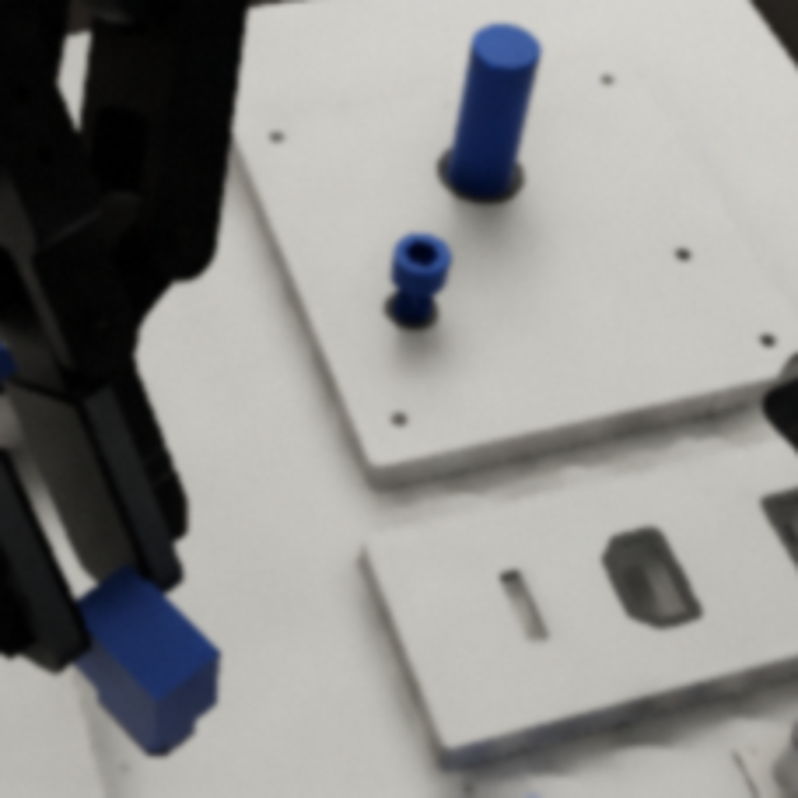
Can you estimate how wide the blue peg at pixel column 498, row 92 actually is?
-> 1.6 cm.
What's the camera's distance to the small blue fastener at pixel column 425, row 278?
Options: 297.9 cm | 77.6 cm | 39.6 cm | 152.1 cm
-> 39.6 cm
